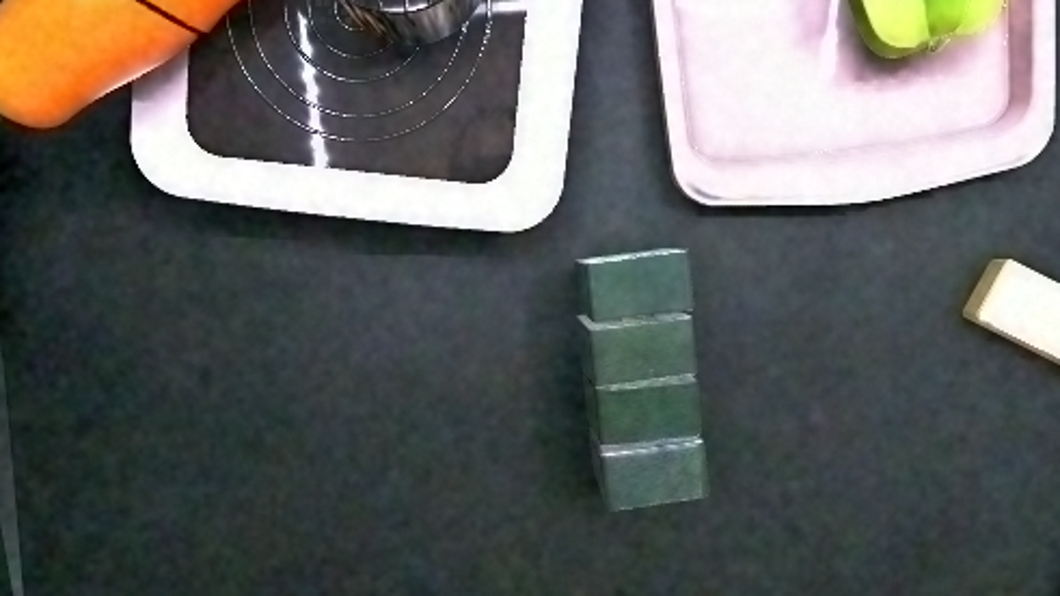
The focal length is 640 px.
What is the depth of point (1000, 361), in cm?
26.5
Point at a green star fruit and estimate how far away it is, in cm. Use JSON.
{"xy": [899, 20], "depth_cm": 21.9}
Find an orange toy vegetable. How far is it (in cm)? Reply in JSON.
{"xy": [24, 55], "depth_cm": 17.9}
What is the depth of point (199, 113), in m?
0.22
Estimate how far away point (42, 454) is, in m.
0.27
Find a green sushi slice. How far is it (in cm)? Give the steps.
Pixel: (681, 467)
Endpoints: (594, 468), (707, 468)
Size in the image = 707 - 594 = 113 px
Physical size ≈ 4.1 cm
Depth = focal length × physical size / size in the image = 640 × 4.1 / 113 = 23.2 cm
